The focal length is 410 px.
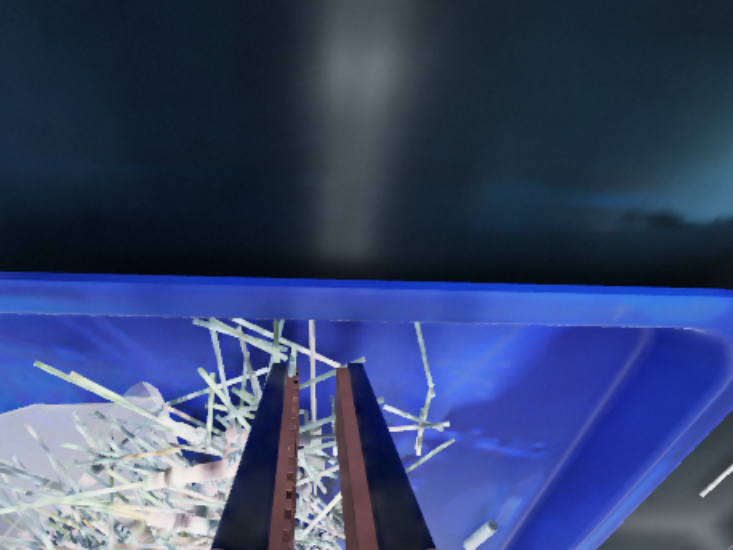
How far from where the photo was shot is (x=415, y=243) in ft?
0.394

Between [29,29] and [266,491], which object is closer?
[266,491]

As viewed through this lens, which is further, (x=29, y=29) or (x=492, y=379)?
(x=492, y=379)

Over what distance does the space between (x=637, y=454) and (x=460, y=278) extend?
9.0cm

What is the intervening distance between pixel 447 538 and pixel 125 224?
0.672 feet

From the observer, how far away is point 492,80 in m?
0.101

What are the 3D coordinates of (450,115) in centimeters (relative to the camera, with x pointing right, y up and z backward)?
(1.8, 3.6, -10.4)

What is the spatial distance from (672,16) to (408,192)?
0.061 m

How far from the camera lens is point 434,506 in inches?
7.30

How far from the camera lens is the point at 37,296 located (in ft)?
0.277

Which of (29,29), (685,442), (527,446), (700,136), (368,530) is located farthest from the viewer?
(527,446)

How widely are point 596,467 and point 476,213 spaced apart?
0.115m

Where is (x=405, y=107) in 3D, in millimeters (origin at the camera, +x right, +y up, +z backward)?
(8, 38, -102)

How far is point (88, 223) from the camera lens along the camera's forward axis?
108 millimetres

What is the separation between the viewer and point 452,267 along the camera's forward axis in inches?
4.94

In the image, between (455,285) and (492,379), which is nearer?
(455,285)

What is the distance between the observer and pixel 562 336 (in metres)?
0.137

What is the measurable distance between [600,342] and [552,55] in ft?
0.284

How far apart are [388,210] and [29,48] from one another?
90 mm

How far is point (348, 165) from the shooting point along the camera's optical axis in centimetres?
10.7

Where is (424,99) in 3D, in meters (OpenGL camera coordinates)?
(0.012, 0.039, -0.101)

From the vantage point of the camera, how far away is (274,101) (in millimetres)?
98

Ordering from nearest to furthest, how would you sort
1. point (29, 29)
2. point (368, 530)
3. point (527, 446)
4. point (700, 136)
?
point (368, 530) < point (29, 29) < point (700, 136) < point (527, 446)
